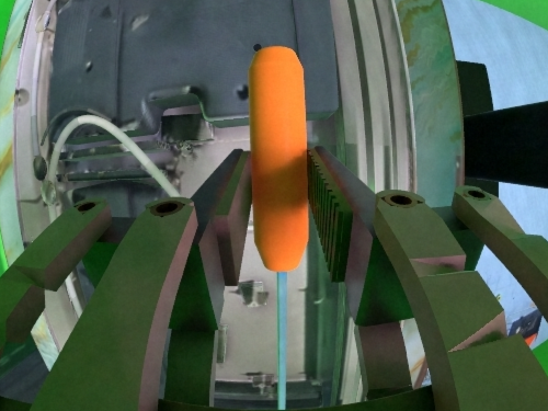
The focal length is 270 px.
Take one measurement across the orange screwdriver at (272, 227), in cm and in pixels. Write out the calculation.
Real size: about 2.2 cm
Opposite edges: (253, 228), (307, 226)
Size in pixels = sqrt((307 - 253)^2 + (228 - 226)^2) = 54 px
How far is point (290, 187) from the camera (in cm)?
9.9
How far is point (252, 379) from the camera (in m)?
0.243
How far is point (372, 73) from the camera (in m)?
0.179
